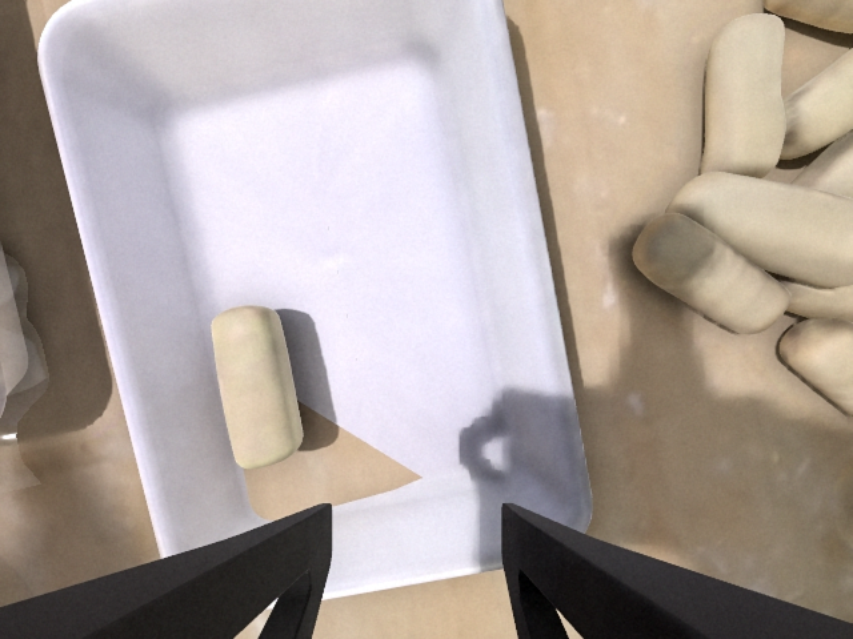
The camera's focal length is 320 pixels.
<question>Longest side of the dough roll at (x=679, y=252) — how long, in millimetres?</question>
<answer>Approximately 65mm.</answer>
<question>Could you estimate how far the dough roll at (x=679, y=252) is from the camera, in millimetres?</question>
<answer>Close to 127mm.</answer>
